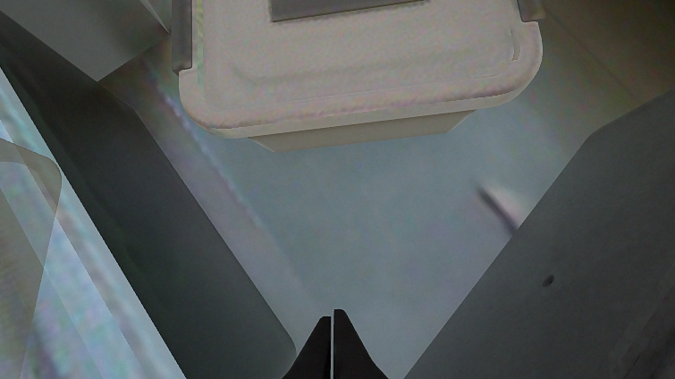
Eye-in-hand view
The estimated depth of pixel (66, 171) from the camera is 19 centimetres.
The estimated depth of pixel (512, 76) from the camera is 24 centimetres.
The estimated depth of pixel (203, 307) from the camera is 23 centimetres.
The estimated depth of pixel (248, 18) from the camera is 27 centimetres.
The estimated depth of pixel (59, 341) from the camera is 14 centimetres.
The estimated depth of pixel (461, 355) from the camera is 23 centimetres.
